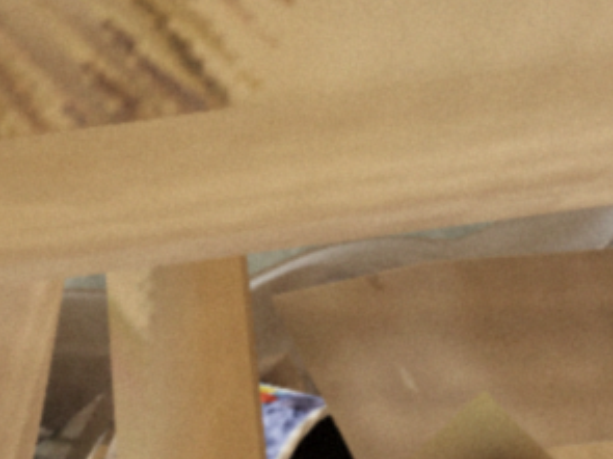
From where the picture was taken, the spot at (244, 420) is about 12.0 cm away.
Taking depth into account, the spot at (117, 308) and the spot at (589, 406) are 8.9 cm apart.
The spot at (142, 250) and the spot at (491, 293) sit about 6.3 cm from each other.
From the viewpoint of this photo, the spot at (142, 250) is 10.1 cm away.
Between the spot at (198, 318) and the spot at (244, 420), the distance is 2.0 cm.
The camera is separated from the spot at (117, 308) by 12.4 cm.
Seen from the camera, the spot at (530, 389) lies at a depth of 11.5 cm.
